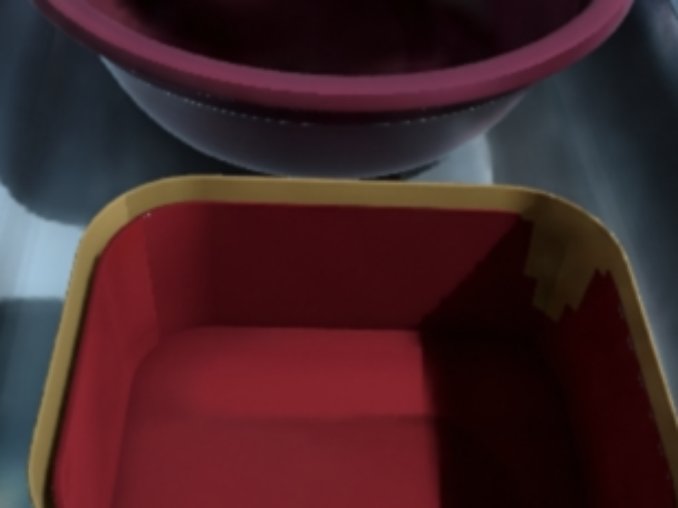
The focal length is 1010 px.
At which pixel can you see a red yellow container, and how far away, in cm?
[555,249], 40.9 cm

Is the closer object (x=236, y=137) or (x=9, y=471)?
(x=9, y=471)

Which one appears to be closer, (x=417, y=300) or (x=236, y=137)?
(x=417, y=300)

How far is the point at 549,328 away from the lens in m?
0.434

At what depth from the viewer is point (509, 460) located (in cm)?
40.8

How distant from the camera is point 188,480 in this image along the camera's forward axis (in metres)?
0.394

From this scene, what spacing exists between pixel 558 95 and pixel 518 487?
27.4 cm

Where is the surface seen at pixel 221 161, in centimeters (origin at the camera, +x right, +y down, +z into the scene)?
(-6.4, -5.0, 54.5)

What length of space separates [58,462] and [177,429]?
0.098 m

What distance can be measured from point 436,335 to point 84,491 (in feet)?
0.573

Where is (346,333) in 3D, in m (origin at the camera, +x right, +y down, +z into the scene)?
(0.003, 0.035, 0.449)

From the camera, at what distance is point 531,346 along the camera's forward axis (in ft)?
1.468

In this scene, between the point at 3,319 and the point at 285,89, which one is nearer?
the point at 285,89

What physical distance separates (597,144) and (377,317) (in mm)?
183

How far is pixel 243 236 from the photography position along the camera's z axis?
0.411 meters

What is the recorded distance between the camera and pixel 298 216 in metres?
0.405

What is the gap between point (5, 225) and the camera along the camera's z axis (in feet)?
1.616

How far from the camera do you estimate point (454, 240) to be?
0.415m
